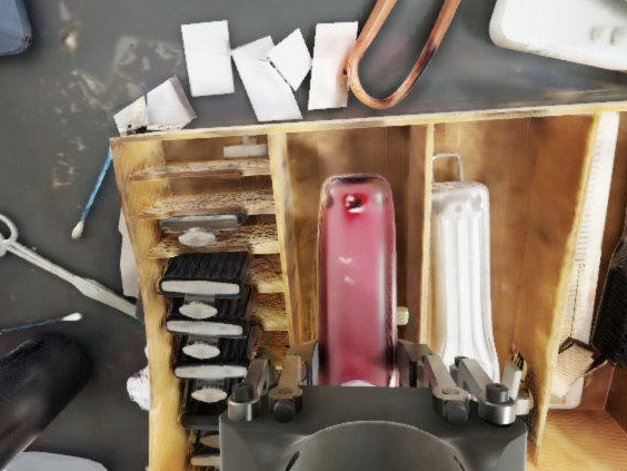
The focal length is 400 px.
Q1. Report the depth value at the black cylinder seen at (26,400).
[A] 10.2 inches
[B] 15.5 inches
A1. [A] 10.2 inches

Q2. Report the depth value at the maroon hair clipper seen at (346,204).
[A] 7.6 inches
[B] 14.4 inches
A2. [A] 7.6 inches

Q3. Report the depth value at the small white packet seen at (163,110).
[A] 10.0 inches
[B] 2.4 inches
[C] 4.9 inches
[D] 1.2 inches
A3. [A] 10.0 inches

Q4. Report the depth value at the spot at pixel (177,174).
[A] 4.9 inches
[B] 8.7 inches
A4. [B] 8.7 inches

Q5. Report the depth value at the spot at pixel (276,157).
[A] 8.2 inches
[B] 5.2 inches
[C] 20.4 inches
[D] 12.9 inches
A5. [A] 8.2 inches

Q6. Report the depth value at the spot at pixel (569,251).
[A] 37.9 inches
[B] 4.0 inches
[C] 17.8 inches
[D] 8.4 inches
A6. [D] 8.4 inches

